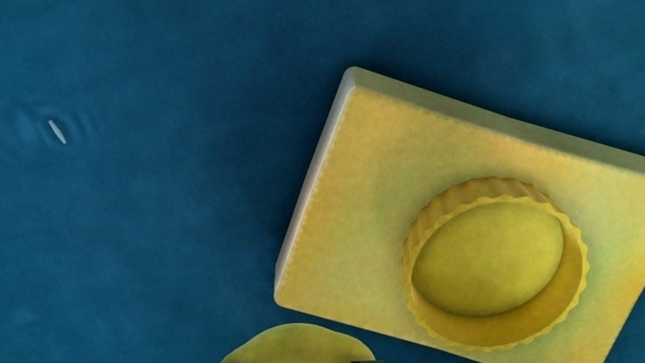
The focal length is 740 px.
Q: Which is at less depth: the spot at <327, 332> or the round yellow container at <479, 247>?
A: the spot at <327, 332>
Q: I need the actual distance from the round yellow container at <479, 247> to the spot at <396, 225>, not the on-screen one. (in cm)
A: approximately 2 centimeters
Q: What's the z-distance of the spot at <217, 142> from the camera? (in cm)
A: approximately 21 centimeters
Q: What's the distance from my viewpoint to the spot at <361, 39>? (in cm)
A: approximately 20 centimeters
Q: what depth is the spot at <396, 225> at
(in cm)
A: approximately 20 centimeters
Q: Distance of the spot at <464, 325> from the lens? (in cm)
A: approximately 20 centimeters
